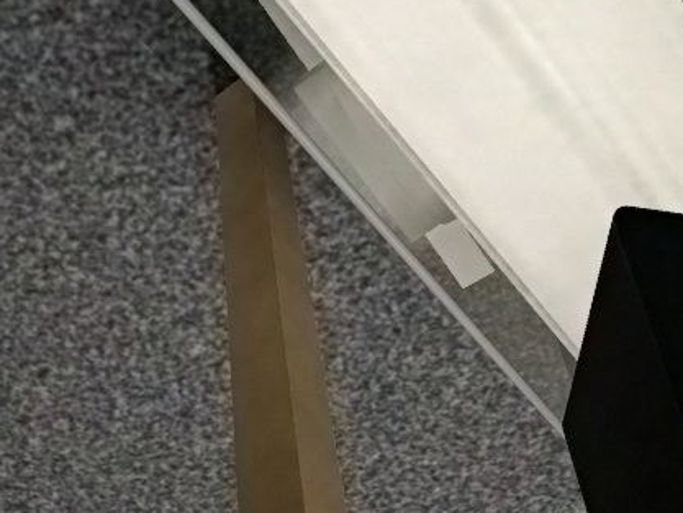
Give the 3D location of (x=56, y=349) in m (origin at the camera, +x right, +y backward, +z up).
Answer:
(-0.211, -0.836, -0.069)

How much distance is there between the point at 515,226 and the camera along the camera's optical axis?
180mm

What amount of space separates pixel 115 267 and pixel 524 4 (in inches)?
26.40

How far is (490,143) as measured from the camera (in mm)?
172

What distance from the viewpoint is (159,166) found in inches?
30.02

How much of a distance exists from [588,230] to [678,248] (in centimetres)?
9.7

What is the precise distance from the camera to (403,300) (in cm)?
84.8

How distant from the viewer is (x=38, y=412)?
86.6cm

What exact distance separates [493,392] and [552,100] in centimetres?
75.4

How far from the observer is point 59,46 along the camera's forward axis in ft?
2.319

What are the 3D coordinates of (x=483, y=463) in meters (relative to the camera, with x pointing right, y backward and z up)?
(0.114, -0.948, -0.167)

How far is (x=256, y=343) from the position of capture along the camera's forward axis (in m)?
0.508

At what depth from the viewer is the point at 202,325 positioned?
0.839 meters

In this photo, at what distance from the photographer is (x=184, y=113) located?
0.743 m

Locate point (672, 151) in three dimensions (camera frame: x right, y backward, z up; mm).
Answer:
(50, -176, 16)
